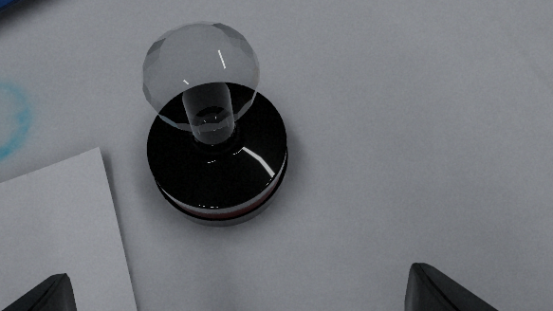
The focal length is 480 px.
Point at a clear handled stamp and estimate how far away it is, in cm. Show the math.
Location: (198, 151)
Edges: (152, 124), (279, 114)
Apparent size = √((279 - 152)² + (124 - 114)²) = 127 px
Actual size ≈ 4.8 cm
Distance from the camera = focal length · actual size / apparent size = 480 · 4.8 / 127 = 18.1 cm
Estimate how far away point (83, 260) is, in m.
0.18
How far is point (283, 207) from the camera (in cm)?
18.6
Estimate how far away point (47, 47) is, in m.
0.23
